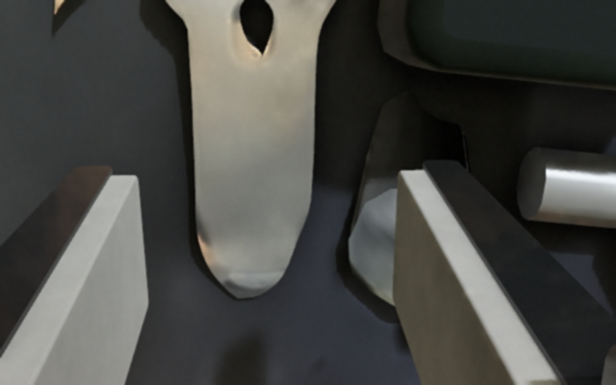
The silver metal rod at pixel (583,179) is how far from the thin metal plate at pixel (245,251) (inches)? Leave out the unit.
2.5
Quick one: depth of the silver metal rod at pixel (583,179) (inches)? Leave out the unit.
5.2
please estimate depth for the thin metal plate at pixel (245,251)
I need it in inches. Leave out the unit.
5.5
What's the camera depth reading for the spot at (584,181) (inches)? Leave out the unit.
5.2
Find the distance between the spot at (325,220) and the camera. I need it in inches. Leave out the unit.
5.6
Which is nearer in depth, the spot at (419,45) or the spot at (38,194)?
spot at (419,45)
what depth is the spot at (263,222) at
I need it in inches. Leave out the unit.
5.4
